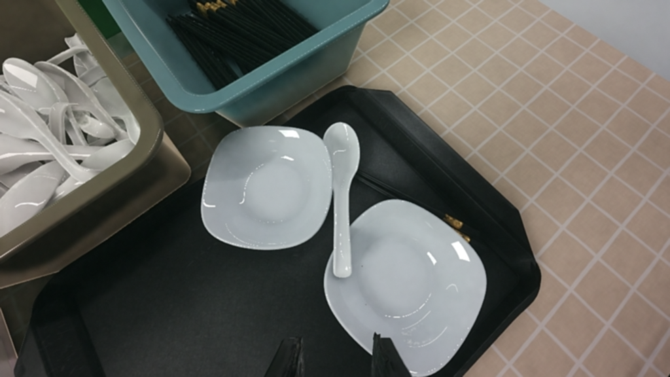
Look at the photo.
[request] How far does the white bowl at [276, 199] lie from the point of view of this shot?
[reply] 8.7 inches
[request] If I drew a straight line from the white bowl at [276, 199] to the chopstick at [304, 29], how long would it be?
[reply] 9.4 inches
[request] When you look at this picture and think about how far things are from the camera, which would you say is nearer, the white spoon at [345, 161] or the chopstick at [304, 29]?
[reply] the white spoon
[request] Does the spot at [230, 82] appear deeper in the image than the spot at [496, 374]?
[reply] yep
